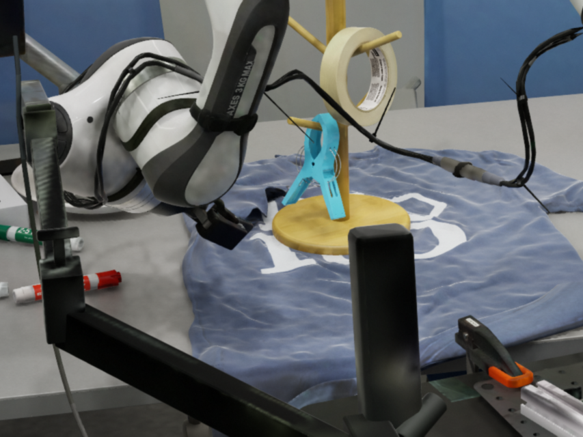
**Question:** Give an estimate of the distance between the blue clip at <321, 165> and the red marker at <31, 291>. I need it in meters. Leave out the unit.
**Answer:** 0.37

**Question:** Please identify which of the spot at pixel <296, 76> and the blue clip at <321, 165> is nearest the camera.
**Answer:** spot at pixel <296, 76>

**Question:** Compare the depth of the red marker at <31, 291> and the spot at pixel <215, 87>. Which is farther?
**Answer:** red marker at <31, 291>

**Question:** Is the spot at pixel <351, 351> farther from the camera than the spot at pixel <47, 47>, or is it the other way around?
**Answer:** spot at pixel <47, 47>

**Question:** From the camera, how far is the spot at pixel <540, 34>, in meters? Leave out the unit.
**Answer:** 3.07

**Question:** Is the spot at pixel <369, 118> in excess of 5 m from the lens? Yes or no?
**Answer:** No.

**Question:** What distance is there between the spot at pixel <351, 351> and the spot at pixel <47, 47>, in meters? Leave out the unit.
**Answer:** 1.20

